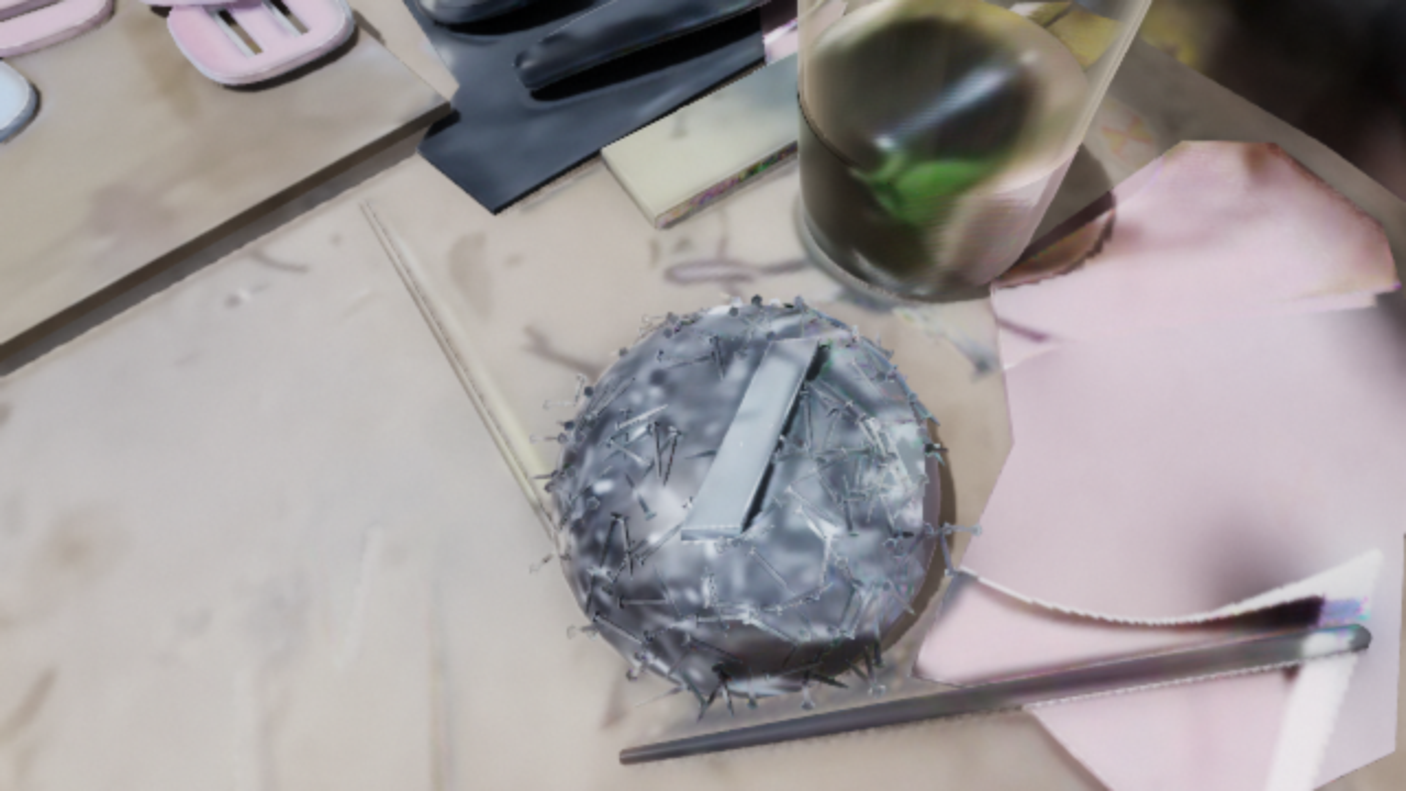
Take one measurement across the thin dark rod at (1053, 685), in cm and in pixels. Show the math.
Actual span ≈ 15.8 cm
Endpoints: (619, 757), (1370, 634)
Span in pixels = sqrt((1370 - 619)^2 + (757 - 634)^2) = 761 px
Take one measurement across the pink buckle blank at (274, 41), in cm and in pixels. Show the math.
Actual span ≈ 4.4 cm
Endpoints: (174, 41), (340, 41)
Span in pixels = 340 - 174 = 166 px
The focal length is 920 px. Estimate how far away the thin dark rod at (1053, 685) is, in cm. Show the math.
Distance = focal length * actual span / span in pixels = 920 * 15.8 / 761 = 19.1 cm
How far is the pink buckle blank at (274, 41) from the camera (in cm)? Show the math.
Distance = focal length * actual span / span in pixels = 920 * 4.4 / 166 = 24.4 cm
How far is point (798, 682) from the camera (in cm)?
18.3
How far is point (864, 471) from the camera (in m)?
0.182
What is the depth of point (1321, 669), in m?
0.195
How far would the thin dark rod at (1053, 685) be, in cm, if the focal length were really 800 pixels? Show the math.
Distance = focal length * actual span / span in pixels = 800 * 15.8 / 761 = 16.6 cm
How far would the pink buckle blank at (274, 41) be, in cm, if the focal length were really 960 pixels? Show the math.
Distance = focal length * actual span / span in pixels = 960 * 4.4 / 166 = 25.4 cm
